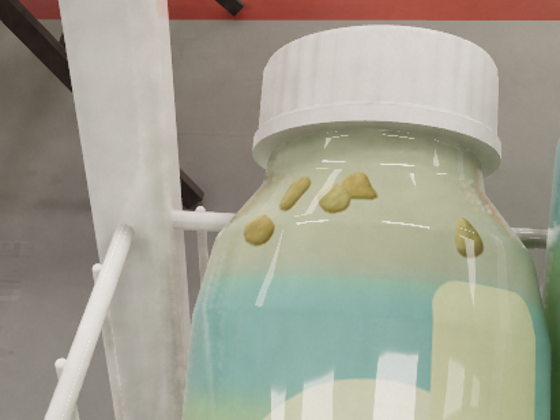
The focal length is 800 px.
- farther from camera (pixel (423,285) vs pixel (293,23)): Pixel (293,23)
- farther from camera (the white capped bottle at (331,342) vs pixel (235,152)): Pixel (235,152)
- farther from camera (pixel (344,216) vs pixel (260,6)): Pixel (260,6)
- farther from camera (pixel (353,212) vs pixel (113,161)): Pixel (113,161)
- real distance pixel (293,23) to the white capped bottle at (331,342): 1.263m
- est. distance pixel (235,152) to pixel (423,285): 0.924m
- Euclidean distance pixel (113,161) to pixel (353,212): 0.052m
